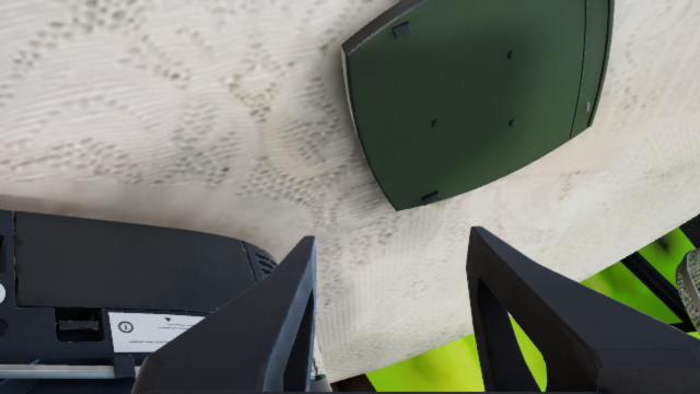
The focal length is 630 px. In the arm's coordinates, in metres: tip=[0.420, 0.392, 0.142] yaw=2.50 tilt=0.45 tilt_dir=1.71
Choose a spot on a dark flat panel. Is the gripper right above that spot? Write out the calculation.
Dark flat panel: pixel (415, 91)
Spot straight below the gripper: above the image
Gap right in the image ≈ 0.063 m
Gap up in the image ≈ -0.063 m
Image right, in the arm's axes = (cos(yaw), sin(yaw)) = (cos(2.50), sin(2.50)) = (-0.801, 0.598)
Image up, in the arm's axes = (-sin(yaw), cos(yaw)) = (-0.598, -0.801)
Move = gap right * image right + gap up * image up = 0.063 * (-0.801, 0.598) + (-0.063) * (-0.598, -0.801) = (-0.013, 0.088) m
Goal = tip + move = (0.420, 0.392) + (-0.013, 0.088) = (0.407, 0.480) m
Length of the move = sqrt((-0.013)^2 + 0.088^2) = 0.089 m
Lined up (within 0.02 m)? 0.089 >= 0.02, so no
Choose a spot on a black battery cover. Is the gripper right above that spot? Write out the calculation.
Black battery cover: pixel (103, 271)
Spot straight below the gripper: above the image
Gap right in the image ≈ -0.095 m
Gap up in the image ≈ -0.093 m
Image right, in the arm's axes = (cos(yaw), sin(yaw)) = (cos(2.50), sin(2.50)) = (-0.801, 0.598)
Image up, in the arm's axes = (-sin(yaw), cos(yaw)) = (-0.598, -0.801)
Move = gap right * image right + gap up * image up = -0.095 * (-0.801, 0.598) + (-0.093) * (-0.598, -0.801) = (0.132, 0.018) m
Goal = tip + move = (0.420, 0.392) + (0.132, 0.018) = (0.552, 0.410) m
Length of the move = sqrt(0.132^2 + 0.018^2) = 0.133 m
Lined up (within 0.02 m)? 0.133 >= 0.02, so no
